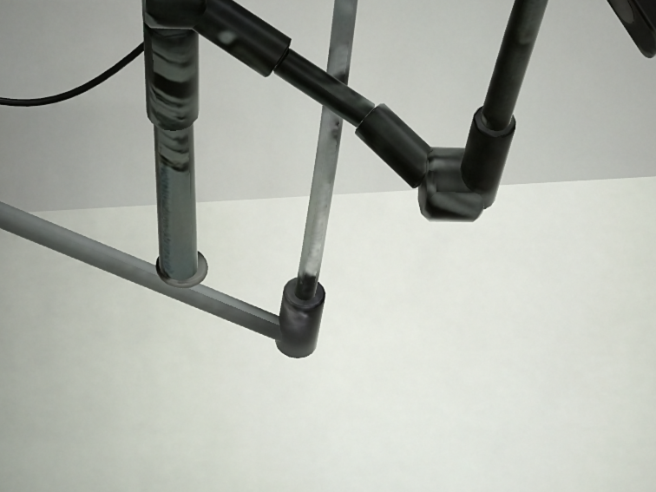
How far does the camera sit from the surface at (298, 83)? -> I'd estimate 1.56 metres.
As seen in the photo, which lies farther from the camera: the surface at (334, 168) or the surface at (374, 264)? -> It would be the surface at (374, 264).
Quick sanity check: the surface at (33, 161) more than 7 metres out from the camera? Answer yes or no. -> no
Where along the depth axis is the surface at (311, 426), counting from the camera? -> Looks like 2.58 metres.
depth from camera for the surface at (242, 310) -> Approximately 1.89 metres.
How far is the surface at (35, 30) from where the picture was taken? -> Estimated at 2.85 metres.
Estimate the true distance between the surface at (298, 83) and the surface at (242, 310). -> 0.36 metres or so.
